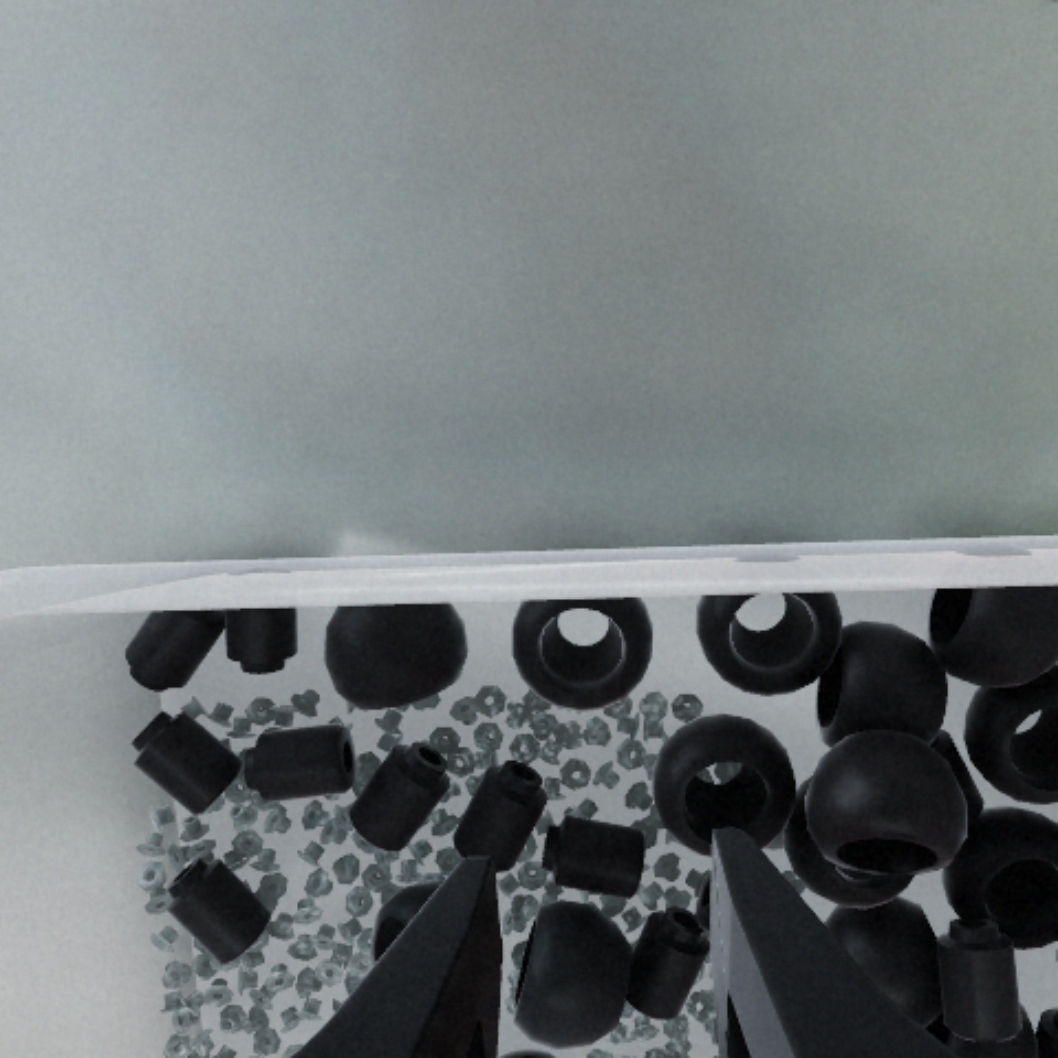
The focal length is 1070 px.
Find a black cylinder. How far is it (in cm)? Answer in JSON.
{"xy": [516, 799], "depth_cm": 13.4}
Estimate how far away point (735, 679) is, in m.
0.130
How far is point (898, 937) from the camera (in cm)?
13.5
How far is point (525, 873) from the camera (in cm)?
14.6
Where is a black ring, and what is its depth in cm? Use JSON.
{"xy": [565, 688], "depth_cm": 13.1}
